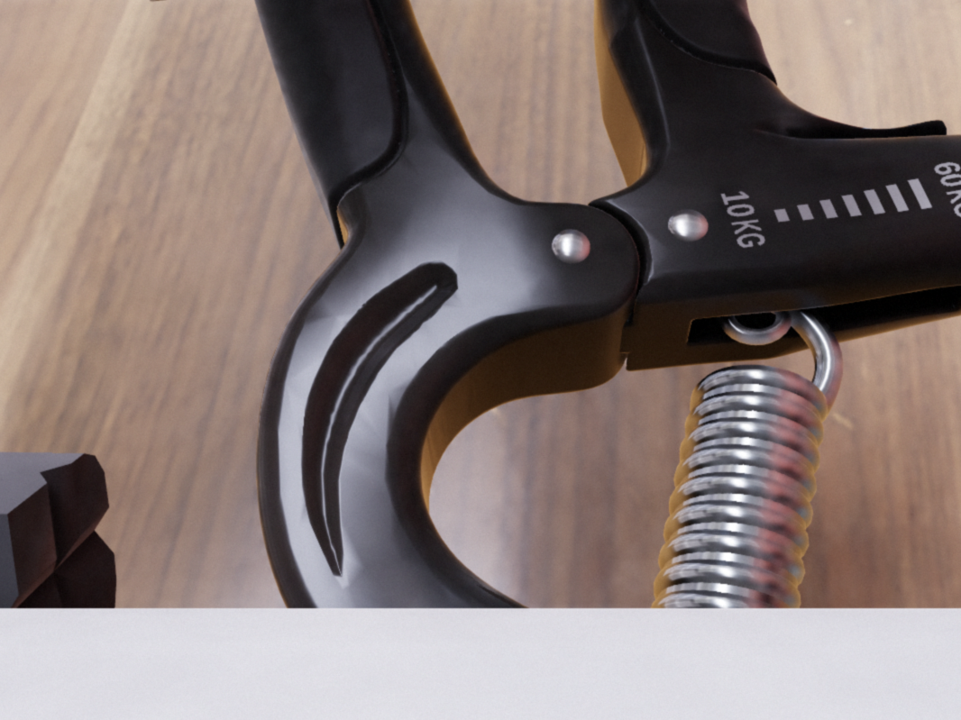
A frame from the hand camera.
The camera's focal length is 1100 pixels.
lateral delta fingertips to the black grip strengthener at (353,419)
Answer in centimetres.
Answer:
Left 1.9 centimetres.
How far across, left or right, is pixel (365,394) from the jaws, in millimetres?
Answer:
Left 19 millimetres.
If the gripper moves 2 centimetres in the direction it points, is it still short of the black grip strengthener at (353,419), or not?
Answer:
No.
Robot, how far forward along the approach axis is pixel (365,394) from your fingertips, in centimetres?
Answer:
1.1 centimetres.
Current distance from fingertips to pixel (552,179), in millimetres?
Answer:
183 millimetres.
